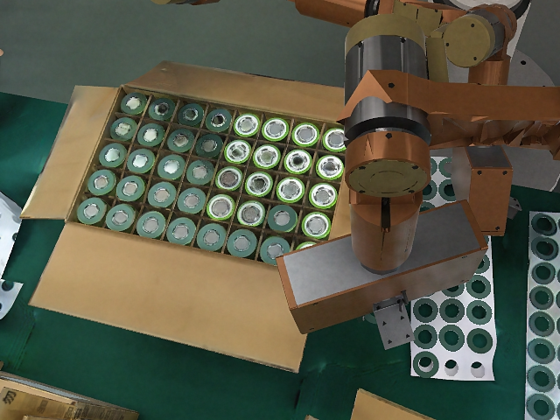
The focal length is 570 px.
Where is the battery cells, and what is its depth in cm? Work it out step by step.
Pixel: (204, 143)
Opposite edges: (196, 142), (222, 148)
Size in pixels = √((222 − 196)² + (148 − 142)²) = 27 px
Actual size ≈ 3.3 cm
Distance = focal length × actual size / size in pixels = 570 × 3.3 / 27 = 69.7 cm
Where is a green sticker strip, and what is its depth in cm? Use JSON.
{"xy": [555, 332], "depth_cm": 70.9}
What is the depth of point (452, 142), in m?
0.332
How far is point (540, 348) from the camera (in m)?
0.703
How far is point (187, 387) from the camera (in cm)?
70.8
